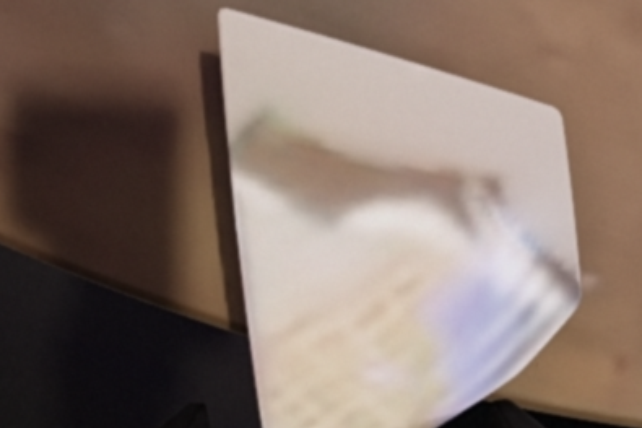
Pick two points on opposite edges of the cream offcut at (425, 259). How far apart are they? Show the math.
True span ≈ 4.9 cm
Opposite edges: (242, 279), (576, 243)
Apparent span = sqrt((576 - 242)^2 + (279 - 243)^2) = 336 px
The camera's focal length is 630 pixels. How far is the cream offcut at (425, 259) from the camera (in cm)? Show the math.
Depth = focal length * true span / apparent span = 630 * 4.9 / 336 = 9.2 cm
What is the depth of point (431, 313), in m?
0.091
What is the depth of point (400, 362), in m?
0.093
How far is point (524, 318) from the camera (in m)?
0.091
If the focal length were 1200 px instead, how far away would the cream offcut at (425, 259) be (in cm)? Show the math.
Depth = focal length * true span / apparent span = 1200 * 4.9 / 336 = 17.5 cm
